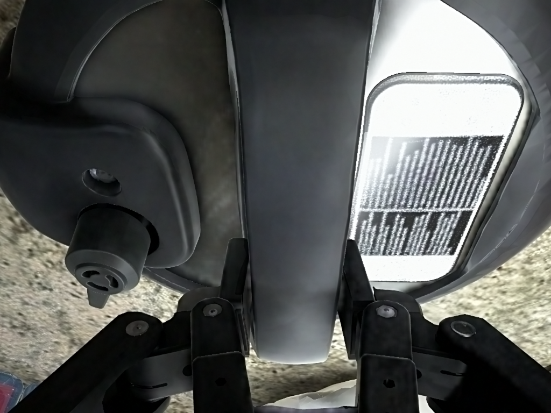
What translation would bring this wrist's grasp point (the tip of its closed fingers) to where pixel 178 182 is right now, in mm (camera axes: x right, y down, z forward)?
(-40, -27, -2)

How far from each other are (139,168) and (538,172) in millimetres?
138

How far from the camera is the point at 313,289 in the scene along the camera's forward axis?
0.151 meters

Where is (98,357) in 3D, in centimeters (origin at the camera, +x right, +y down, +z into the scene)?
(-4.2, 3.5, 12.2)

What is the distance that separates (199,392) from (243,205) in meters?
0.093

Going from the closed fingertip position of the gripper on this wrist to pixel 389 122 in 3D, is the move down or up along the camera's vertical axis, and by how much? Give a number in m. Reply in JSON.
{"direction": "up", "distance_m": 0.046}

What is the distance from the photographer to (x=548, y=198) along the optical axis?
192 millimetres

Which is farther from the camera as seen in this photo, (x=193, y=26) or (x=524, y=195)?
(x=524, y=195)

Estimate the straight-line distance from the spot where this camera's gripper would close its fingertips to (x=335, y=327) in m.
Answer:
0.289

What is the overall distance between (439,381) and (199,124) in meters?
0.107

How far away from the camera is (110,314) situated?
0.465 m

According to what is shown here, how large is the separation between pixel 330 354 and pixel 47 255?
26.4 cm

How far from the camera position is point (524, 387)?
0.114m

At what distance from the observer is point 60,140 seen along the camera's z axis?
0.567 ft

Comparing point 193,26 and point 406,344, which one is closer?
point 406,344

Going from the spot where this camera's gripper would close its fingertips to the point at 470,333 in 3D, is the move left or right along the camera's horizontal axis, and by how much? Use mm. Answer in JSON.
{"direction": "right", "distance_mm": 42}

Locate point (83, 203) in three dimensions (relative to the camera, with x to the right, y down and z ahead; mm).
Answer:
(-72, -1, 194)

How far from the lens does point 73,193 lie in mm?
191

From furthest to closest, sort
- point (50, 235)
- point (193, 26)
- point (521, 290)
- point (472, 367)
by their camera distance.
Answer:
point (521, 290) > point (50, 235) > point (193, 26) > point (472, 367)

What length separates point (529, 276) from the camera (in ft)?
1.261

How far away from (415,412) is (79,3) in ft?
0.458

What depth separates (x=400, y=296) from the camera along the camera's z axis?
0.151 metres

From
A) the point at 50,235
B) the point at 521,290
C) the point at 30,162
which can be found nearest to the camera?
the point at 30,162

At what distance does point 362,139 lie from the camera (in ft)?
0.573

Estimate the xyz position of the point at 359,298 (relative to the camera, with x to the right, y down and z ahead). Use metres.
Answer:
(0.024, 0.026, 0.146)

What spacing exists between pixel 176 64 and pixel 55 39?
3.9cm

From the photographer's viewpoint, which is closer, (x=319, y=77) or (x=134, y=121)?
(x=319, y=77)
